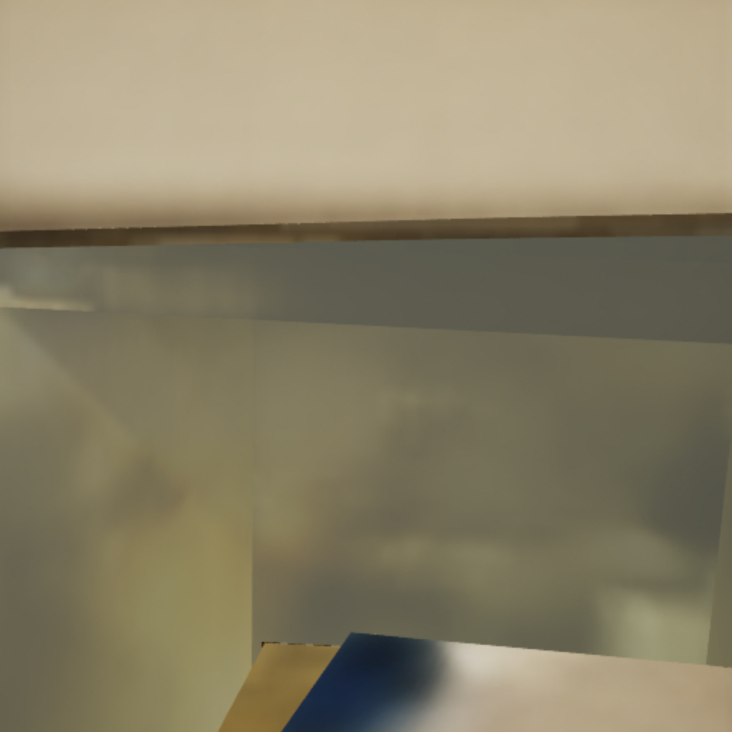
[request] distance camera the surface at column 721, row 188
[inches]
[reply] Roughly 2.6 inches
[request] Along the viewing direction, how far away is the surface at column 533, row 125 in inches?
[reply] Roughly 2.6 inches
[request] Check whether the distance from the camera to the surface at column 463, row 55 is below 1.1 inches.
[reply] No
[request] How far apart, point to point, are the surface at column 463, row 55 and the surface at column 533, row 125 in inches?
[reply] Roughly 0.3 inches
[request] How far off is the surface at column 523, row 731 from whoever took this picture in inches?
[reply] Roughly 3.2 inches
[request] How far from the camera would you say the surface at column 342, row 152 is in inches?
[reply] Roughly 2.6 inches
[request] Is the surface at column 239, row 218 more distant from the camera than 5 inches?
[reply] No
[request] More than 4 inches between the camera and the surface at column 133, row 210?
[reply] No
